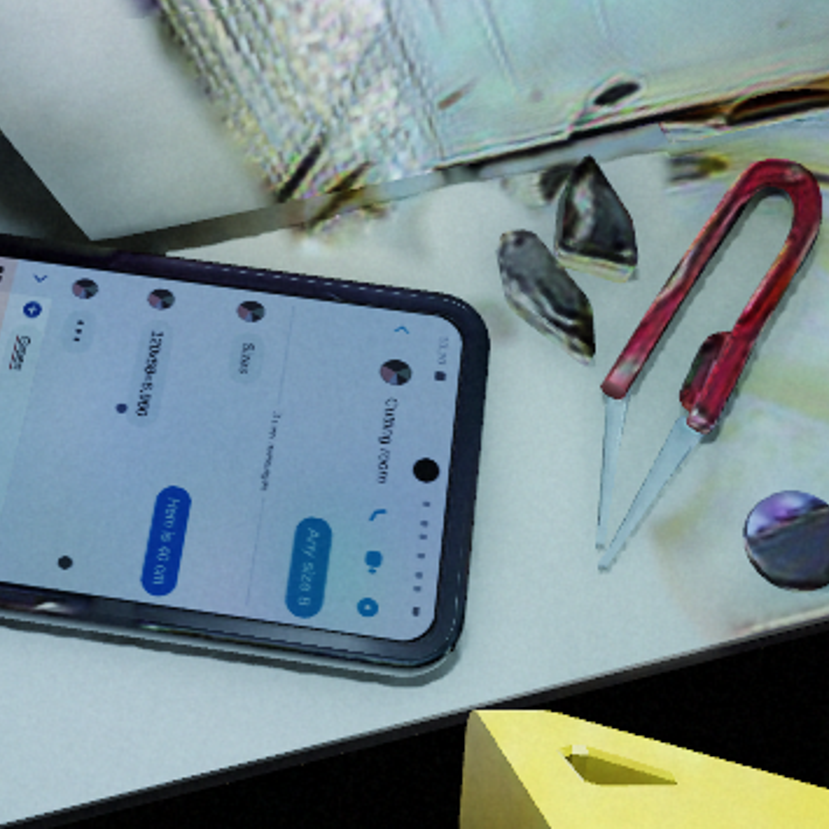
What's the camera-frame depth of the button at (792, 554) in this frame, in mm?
around 236 millimeters

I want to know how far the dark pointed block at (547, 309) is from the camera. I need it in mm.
around 250 millimeters

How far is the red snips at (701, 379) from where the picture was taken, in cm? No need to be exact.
around 24 centimeters

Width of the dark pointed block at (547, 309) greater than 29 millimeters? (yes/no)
no

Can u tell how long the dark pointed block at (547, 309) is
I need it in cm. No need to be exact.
around 3 centimeters

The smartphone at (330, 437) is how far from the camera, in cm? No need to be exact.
around 24 centimeters

